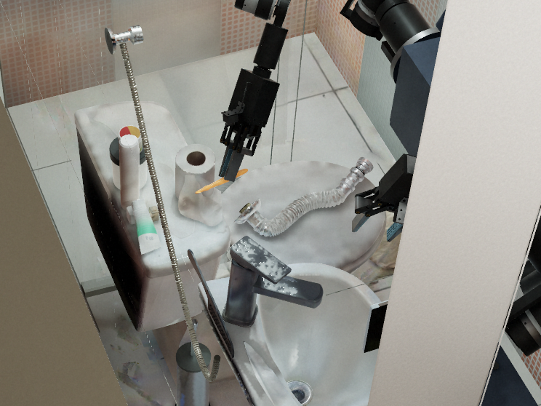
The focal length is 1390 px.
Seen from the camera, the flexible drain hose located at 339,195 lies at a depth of 3.65m.
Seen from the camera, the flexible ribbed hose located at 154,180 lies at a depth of 2.95m.
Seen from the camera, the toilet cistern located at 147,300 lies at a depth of 3.27m.
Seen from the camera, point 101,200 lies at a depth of 3.41m.
